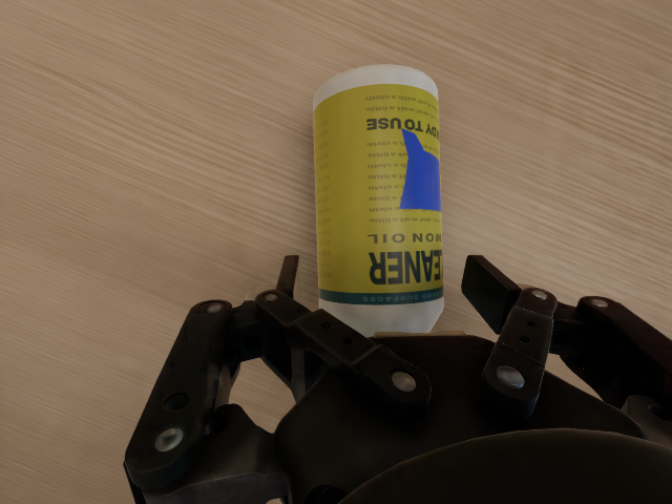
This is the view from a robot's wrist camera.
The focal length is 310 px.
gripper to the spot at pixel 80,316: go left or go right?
Left.

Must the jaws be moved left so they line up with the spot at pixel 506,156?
No.

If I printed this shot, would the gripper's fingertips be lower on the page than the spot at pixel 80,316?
No.

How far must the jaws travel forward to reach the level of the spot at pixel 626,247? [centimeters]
Around 3.3 centimeters.

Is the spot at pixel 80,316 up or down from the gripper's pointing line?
Down.

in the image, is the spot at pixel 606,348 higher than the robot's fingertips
No.

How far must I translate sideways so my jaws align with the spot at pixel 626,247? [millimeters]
Right by 176 millimeters.

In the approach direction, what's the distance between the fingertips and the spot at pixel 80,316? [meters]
Around 0.032 meters.

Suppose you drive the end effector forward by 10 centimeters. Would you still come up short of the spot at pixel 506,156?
No.

